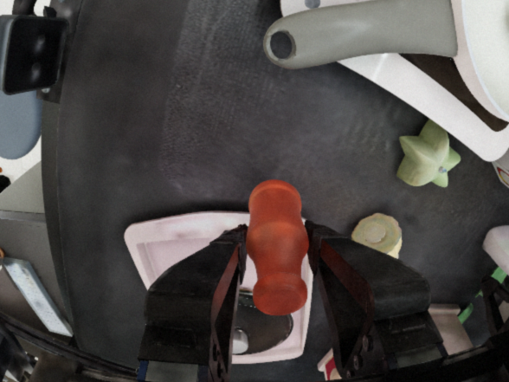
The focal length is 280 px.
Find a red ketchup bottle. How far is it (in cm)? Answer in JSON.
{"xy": [283, 223], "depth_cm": 12.3}
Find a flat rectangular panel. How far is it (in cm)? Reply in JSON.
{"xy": [35, 300], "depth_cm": 61.9}
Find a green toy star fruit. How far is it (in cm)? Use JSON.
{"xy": [428, 162], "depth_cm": 16.2}
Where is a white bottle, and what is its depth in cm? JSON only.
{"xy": [506, 241], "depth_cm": 21.6}
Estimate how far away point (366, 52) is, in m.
0.090
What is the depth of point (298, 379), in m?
0.374
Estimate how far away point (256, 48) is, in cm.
14.9
